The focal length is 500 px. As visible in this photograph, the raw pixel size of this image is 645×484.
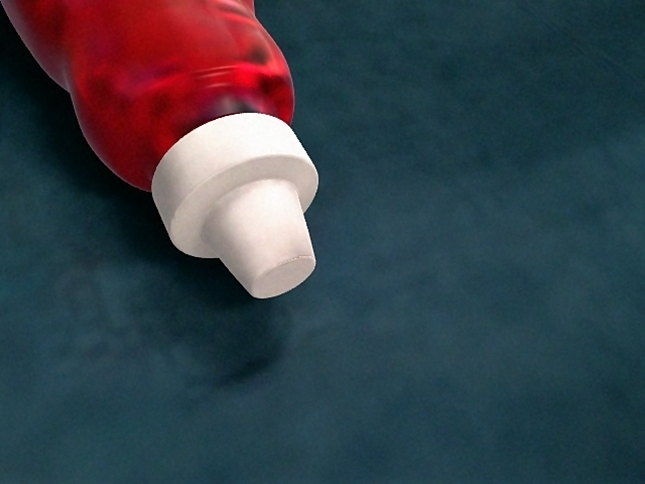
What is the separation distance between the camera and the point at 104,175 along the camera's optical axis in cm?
15.0

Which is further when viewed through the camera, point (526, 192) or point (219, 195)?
point (526, 192)

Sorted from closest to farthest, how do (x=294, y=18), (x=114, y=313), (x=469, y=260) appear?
(x=114, y=313) < (x=469, y=260) < (x=294, y=18)

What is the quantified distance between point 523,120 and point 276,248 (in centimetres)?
13.9

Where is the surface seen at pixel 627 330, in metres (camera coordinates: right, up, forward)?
(0.093, -0.027, 0.153)

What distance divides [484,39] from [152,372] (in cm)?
20.2

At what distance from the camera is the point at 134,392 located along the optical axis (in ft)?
0.39

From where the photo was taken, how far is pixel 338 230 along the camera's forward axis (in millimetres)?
154

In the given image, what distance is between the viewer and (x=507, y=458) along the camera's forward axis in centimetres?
12.4

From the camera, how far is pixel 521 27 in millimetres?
242

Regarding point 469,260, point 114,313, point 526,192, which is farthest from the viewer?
point 526,192

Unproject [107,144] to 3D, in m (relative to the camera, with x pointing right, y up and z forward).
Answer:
(-0.052, 0.024, 0.122)

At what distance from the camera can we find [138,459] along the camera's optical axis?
110 mm

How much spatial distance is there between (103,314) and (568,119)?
0.623 ft

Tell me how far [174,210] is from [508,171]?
0.12m

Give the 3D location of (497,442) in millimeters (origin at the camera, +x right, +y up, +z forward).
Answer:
(44, -50, 126)

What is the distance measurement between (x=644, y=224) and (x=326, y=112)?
0.399ft

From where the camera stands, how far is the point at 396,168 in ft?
0.57

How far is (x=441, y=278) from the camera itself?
0.15 m

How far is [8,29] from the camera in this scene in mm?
178

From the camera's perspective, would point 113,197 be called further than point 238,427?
Yes

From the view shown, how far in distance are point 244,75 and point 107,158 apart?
0.04 m

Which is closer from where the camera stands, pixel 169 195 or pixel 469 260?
pixel 169 195
